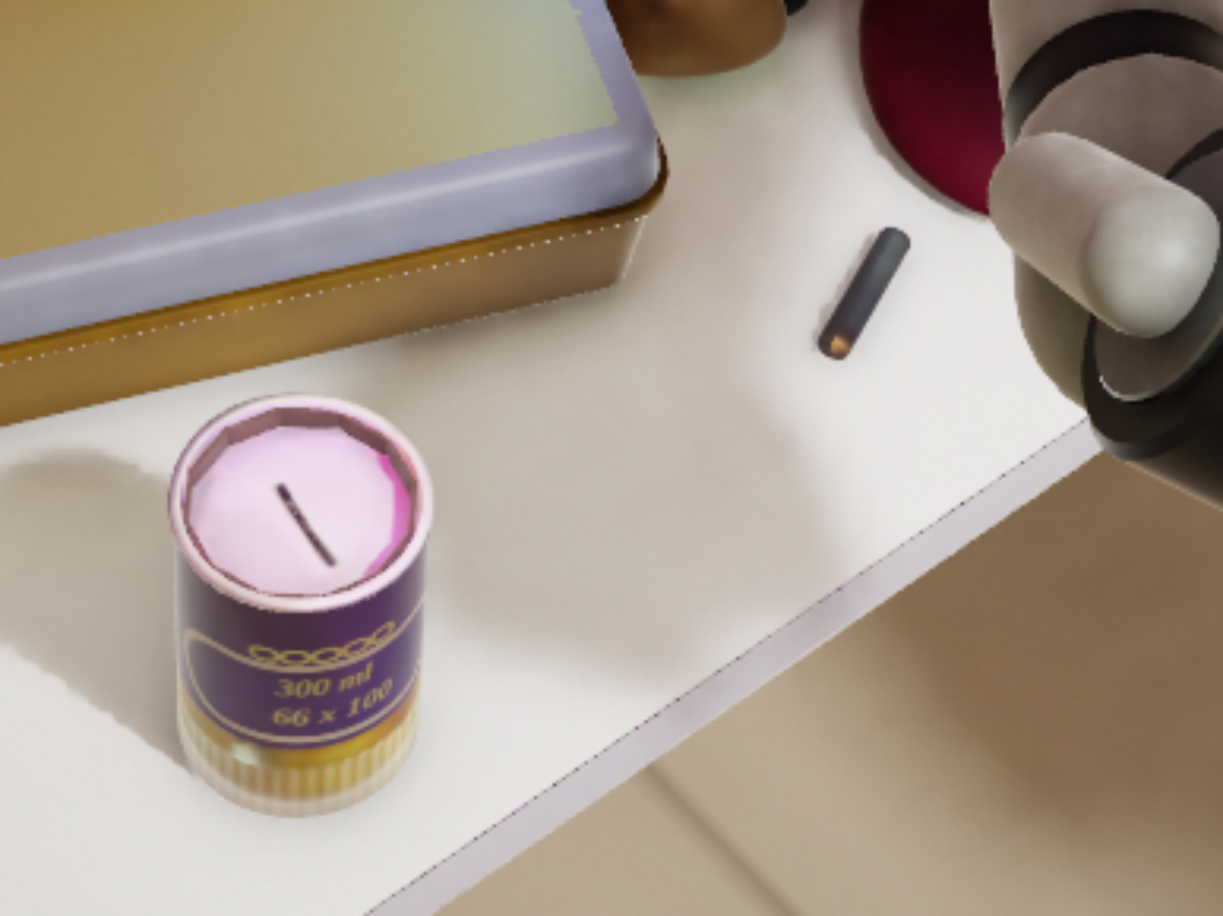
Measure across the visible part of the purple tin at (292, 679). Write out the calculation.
Physical size ≈ 6.4 cm
Edges: (177, 678), (420, 681)
Apparent size = √((420 − 177)² + (681 − 678)²) = 243 px
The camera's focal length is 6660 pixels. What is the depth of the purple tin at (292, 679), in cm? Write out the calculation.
Distance from the camera = focal length × physical size ÷ apparent size = 6660 × 6.4 ÷ 243 = 175.4 cm
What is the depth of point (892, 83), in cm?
192.8
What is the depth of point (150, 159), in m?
1.82
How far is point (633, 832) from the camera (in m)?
2.65
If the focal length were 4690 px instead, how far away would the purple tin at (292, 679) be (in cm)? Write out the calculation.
Distance from the camera = focal length × physical size ÷ apparent size = 4690 × 6.4 ÷ 243 = 123.5 cm
